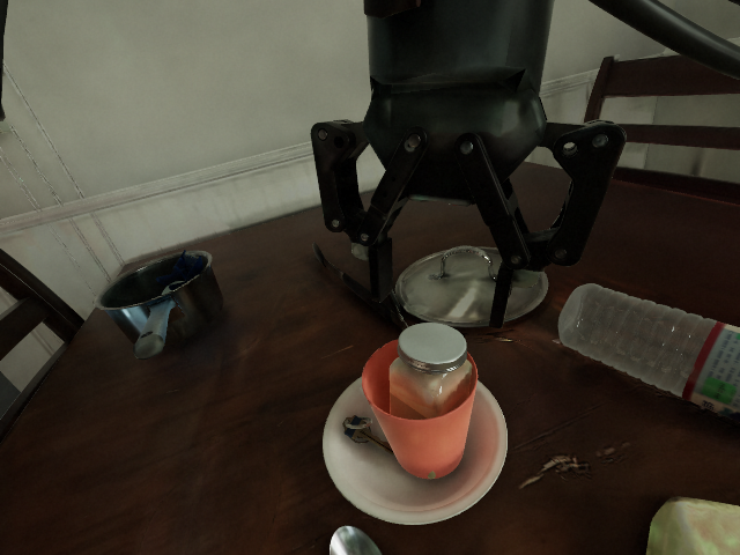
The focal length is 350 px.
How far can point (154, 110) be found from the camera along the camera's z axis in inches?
29.12

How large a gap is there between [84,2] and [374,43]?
0.82m

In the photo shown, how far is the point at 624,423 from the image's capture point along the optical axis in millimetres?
273

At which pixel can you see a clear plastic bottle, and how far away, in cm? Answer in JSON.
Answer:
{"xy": [696, 374], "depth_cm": 24.9}

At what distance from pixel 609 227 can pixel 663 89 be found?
481 millimetres

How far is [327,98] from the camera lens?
2.718 ft

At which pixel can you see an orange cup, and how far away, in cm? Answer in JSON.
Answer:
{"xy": [421, 458], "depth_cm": 23.8}

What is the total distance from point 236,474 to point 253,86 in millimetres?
766

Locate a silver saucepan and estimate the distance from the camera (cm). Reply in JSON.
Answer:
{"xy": [149, 320], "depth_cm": 36.9}

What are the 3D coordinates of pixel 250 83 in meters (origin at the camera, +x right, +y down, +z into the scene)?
(-0.260, -0.421, 0.770)

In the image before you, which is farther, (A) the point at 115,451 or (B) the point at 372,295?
(A) the point at 115,451

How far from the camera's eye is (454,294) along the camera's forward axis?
444 millimetres

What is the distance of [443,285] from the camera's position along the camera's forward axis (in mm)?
465

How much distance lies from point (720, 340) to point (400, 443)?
234 millimetres

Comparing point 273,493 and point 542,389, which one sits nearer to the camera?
point 273,493

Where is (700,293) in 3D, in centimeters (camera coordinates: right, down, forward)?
(35.2, 1.7, 37.8)

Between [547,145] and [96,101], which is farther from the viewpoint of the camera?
[96,101]

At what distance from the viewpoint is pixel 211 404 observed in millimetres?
378

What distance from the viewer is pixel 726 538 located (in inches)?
7.48

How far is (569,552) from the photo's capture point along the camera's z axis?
21.3 centimetres
